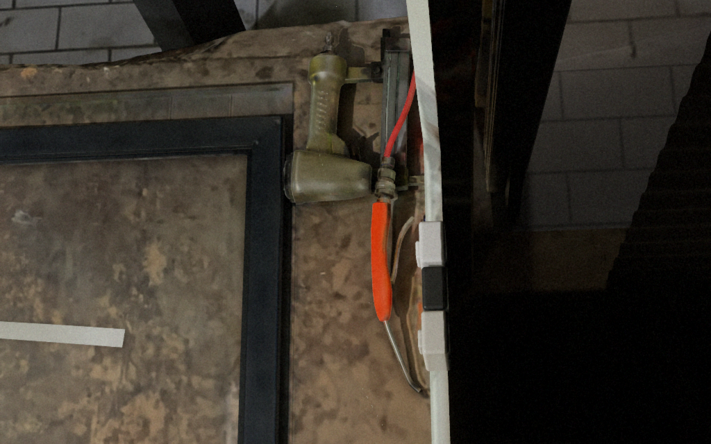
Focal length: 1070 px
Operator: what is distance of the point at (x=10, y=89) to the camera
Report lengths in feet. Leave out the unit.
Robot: 4.4
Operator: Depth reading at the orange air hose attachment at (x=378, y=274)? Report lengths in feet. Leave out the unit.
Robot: 3.8
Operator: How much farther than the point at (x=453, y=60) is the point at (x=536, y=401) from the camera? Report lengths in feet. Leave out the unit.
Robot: 2.6
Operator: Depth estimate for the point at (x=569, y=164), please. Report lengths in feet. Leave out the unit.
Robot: 7.0
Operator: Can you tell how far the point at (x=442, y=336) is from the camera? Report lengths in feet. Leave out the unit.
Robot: 2.7
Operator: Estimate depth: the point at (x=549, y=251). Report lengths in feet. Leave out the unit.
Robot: 6.6
